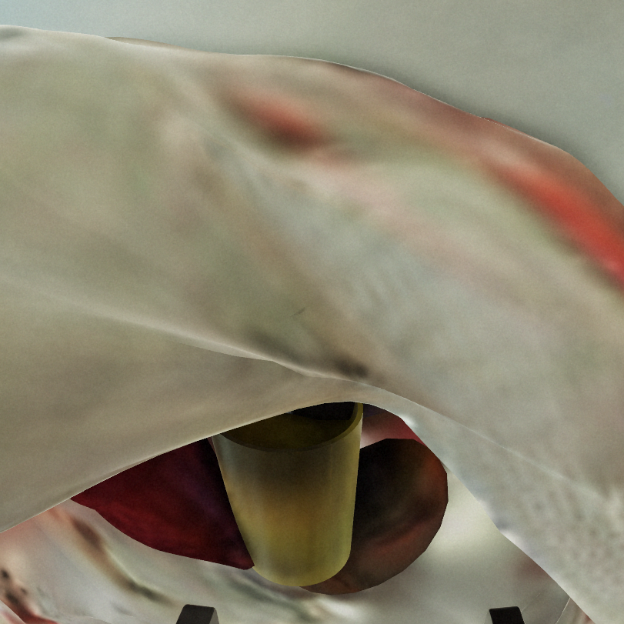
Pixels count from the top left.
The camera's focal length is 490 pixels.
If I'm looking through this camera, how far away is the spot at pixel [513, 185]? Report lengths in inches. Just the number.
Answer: 3.7
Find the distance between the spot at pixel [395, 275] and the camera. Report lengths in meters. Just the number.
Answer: 0.090
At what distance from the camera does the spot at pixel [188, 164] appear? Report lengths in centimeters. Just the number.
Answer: 9.4
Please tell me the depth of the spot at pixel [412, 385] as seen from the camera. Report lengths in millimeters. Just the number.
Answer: 94
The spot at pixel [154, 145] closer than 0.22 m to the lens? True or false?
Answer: True.
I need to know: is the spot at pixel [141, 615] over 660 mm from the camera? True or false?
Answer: False.
